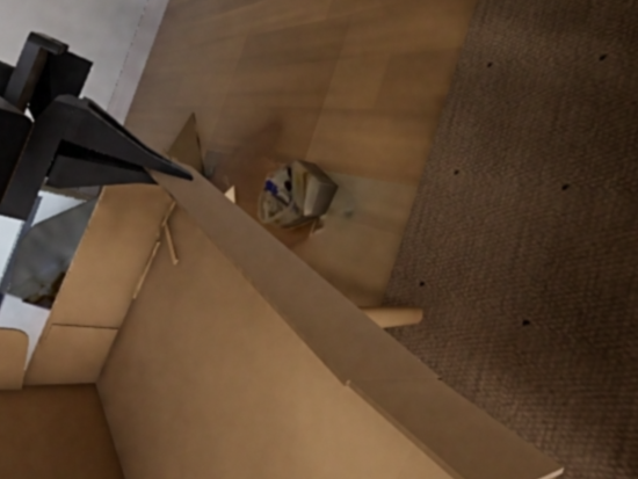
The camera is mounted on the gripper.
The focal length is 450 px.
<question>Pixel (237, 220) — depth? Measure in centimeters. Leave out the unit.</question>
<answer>27.9</answer>
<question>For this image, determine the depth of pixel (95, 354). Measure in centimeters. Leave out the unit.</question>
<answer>42.3</answer>
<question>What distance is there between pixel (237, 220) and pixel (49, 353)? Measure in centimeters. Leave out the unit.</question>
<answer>22.0</answer>
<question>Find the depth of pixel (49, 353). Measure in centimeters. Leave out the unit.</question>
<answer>40.4</answer>
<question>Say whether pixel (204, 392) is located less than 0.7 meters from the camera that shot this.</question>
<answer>Yes</answer>
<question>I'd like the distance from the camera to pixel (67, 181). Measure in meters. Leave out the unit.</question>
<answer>0.292</answer>
